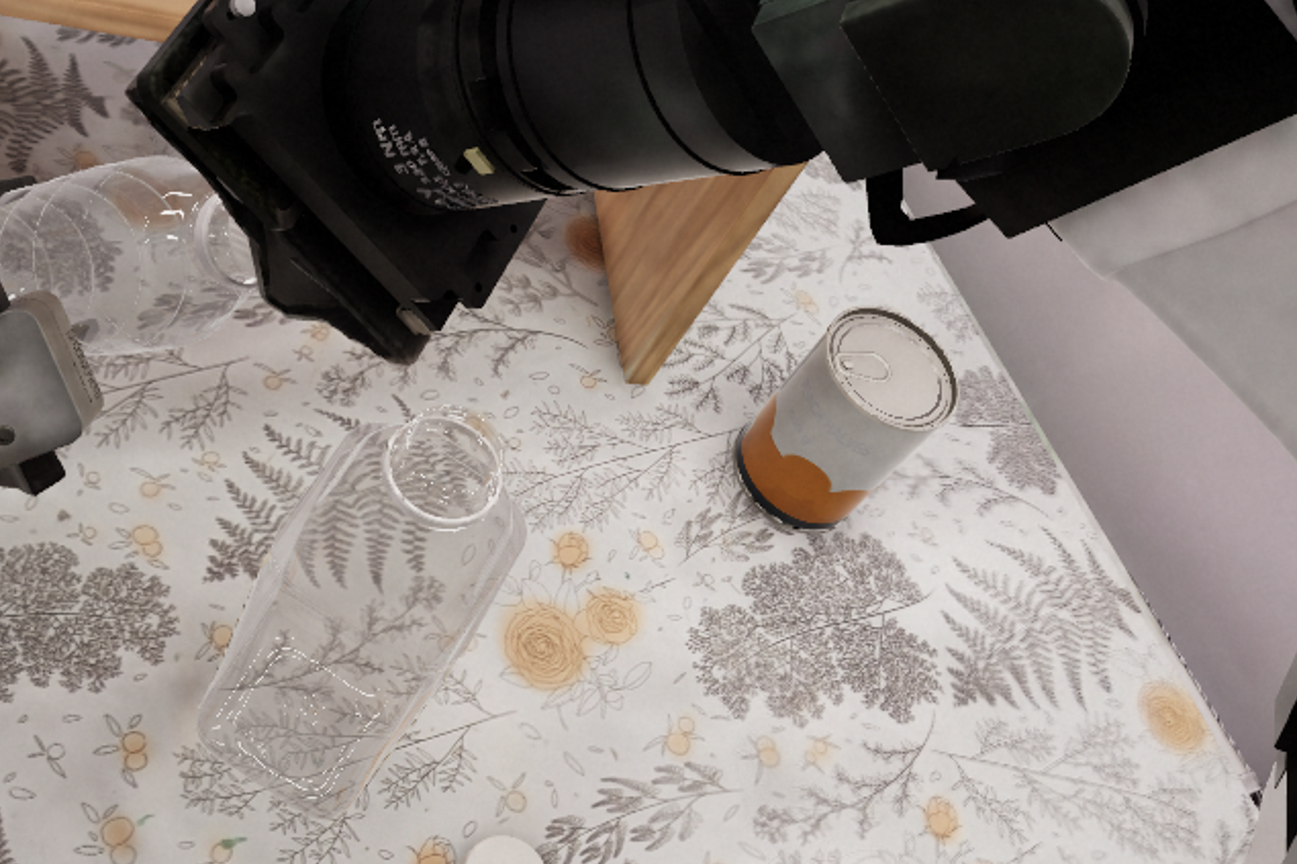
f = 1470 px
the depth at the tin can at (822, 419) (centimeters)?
74.2
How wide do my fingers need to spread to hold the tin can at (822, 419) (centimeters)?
7.2
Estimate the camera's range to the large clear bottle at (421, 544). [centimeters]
48.0
